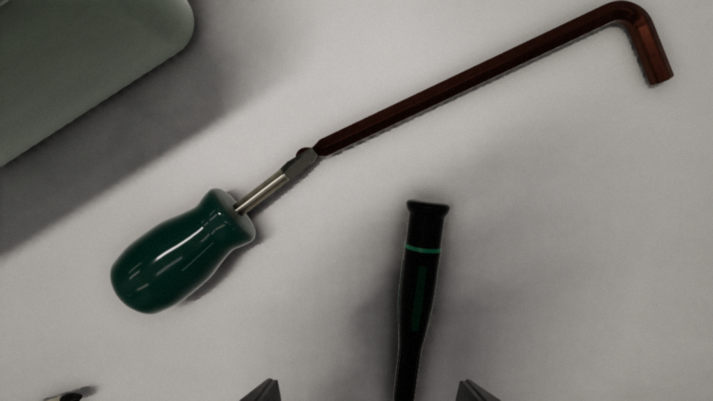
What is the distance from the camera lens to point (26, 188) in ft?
0.625

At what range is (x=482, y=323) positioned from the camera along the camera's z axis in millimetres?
191

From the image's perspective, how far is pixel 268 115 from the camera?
185 mm

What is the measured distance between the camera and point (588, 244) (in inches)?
7.37

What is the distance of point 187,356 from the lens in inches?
7.71

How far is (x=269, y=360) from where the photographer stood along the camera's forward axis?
0.195m

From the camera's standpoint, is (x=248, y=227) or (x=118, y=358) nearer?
(x=248, y=227)

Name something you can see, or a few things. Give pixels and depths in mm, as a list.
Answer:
- dark green stubby screwdriver (165,272): 160 mm

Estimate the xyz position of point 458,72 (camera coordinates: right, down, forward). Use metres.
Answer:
(0.045, -0.057, 0.182)

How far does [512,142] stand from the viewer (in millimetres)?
184

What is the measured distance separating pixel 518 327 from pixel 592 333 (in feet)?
0.113

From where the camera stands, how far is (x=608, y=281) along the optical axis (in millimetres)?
188

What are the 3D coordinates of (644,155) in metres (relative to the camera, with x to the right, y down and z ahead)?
(0.129, -0.020, 0.183)

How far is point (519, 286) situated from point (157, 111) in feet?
0.605

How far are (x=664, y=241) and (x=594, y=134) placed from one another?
0.192 feet

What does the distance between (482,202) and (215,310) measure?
0.441ft
